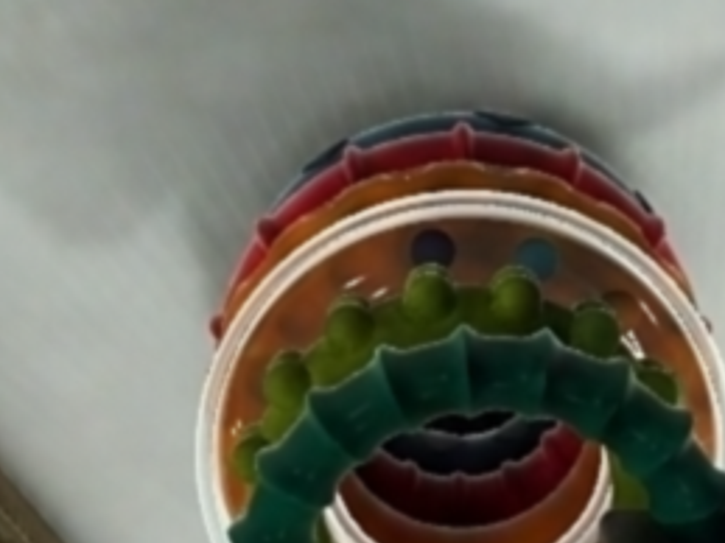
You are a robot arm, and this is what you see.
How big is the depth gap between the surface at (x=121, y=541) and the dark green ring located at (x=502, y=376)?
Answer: 0.161m.
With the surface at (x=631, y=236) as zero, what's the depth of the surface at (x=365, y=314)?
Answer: -0.035m.
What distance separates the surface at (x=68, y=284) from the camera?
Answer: 0.299m.
